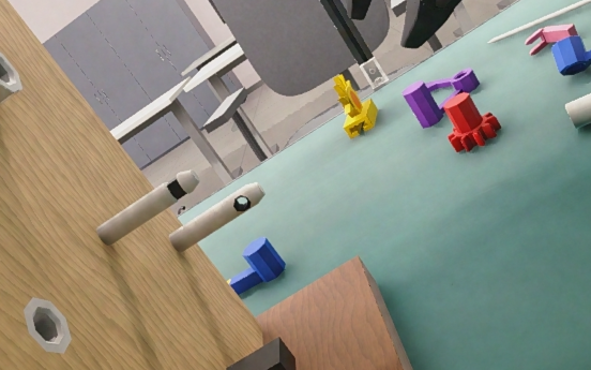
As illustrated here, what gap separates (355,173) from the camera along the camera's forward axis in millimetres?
473

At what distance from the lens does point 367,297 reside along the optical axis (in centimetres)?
26.9

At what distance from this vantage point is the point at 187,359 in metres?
0.21

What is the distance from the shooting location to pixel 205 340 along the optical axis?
22.8cm

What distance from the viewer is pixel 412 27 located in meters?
0.32

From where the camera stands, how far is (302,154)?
2.000 ft

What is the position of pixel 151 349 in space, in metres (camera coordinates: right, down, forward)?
(-0.047, 0.054, 0.187)

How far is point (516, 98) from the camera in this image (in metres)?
0.41

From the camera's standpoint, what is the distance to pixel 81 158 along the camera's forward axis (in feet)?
0.73

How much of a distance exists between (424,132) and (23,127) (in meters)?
0.33

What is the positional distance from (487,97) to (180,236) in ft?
0.96

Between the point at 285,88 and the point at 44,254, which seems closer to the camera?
the point at 44,254

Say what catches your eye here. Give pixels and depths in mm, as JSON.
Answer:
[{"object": "clip", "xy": [554, 33], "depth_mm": 451}, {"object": "yellow spiky block", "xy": [364, 115], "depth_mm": 544}, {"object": "red pinion", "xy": [472, 133], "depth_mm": 382}]

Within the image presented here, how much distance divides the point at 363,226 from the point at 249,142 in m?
1.35

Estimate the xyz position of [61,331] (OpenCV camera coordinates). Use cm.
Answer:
(-6.2, 3.9, 15.0)

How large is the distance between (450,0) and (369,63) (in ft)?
1.15

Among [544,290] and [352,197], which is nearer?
[544,290]

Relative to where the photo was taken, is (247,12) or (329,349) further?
(247,12)
